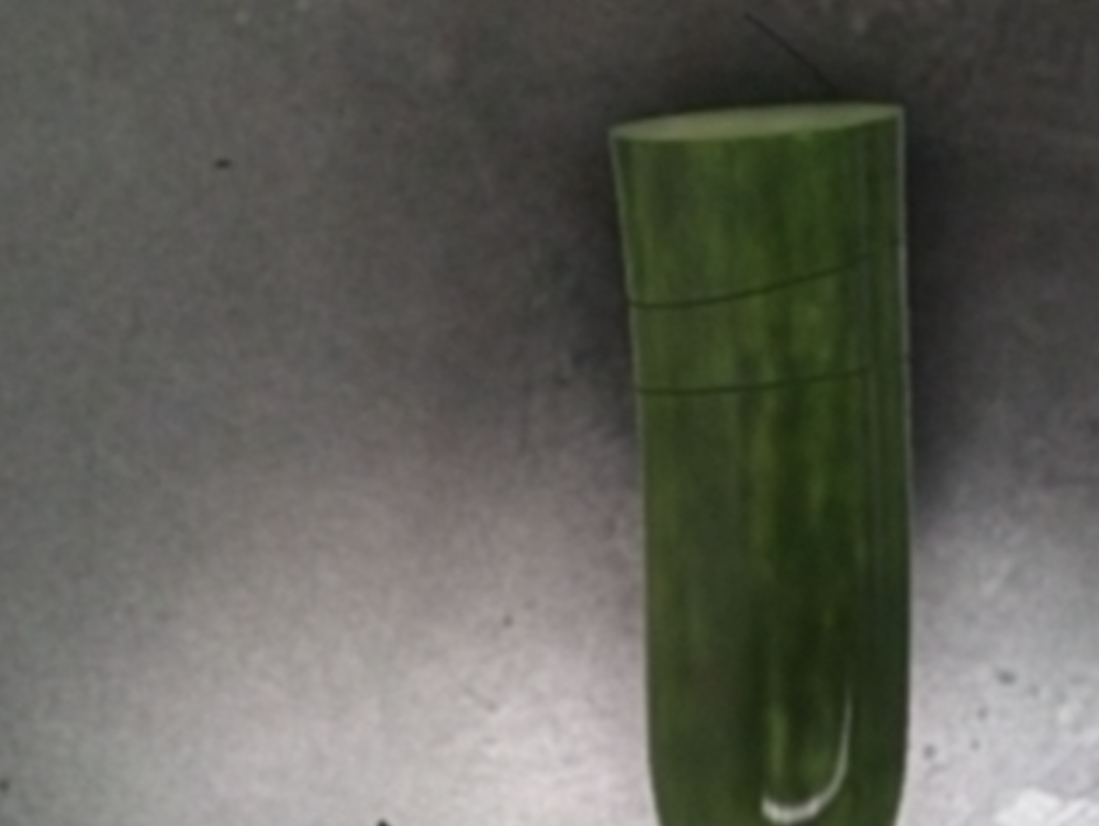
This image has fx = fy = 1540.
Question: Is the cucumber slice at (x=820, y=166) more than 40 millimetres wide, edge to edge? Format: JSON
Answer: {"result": false}

